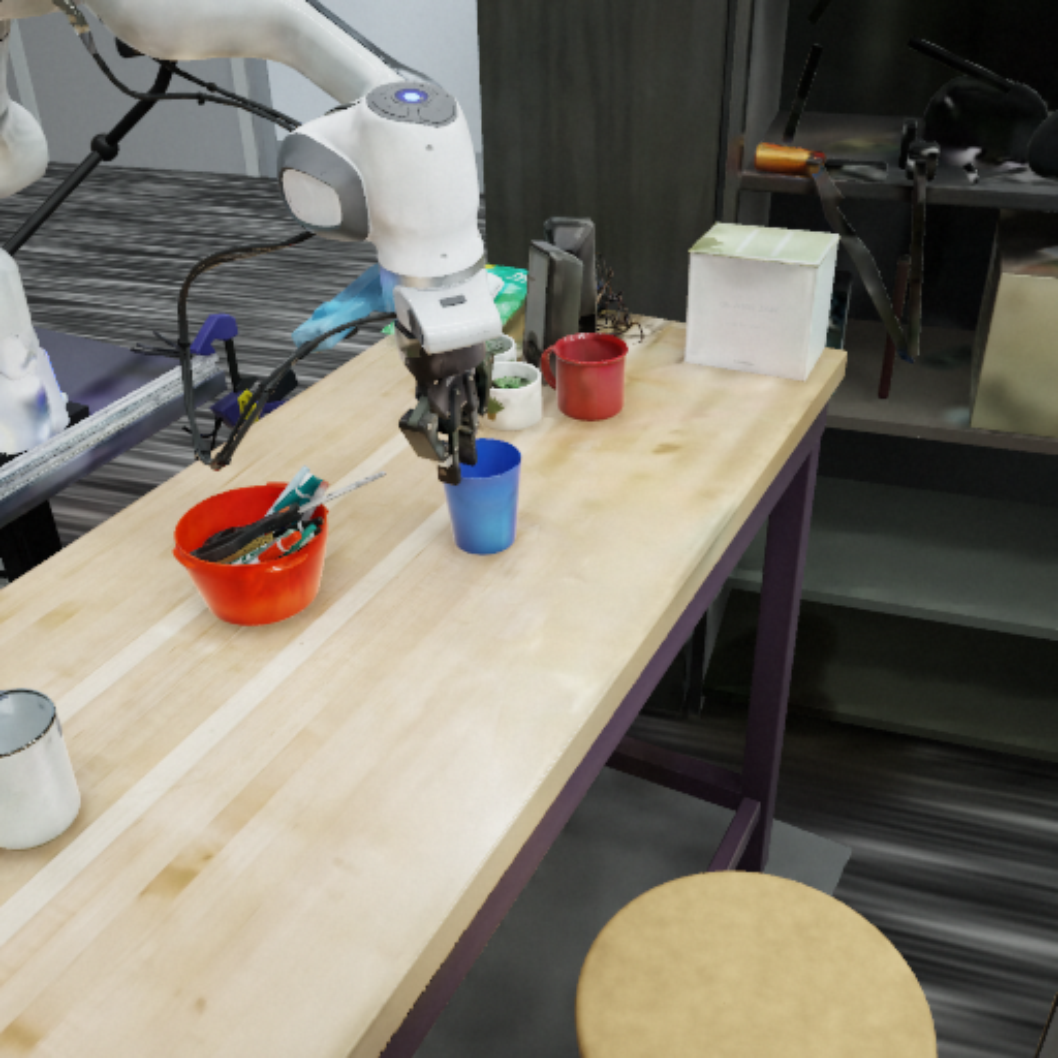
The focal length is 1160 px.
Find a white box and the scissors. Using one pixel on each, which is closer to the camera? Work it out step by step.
White box: at (778, 271), depth ≈ 140.9 cm
Scissors: at (238, 540), depth ≈ 105.2 cm
Comparison: 105.2 < 140.9
Answer: scissors
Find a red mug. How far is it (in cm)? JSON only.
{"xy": [589, 372], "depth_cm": 135.3}
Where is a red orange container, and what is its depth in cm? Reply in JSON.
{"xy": [259, 589], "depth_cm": 103.0}
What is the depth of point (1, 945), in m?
0.781
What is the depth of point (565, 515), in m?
1.218
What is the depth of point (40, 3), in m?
1.047
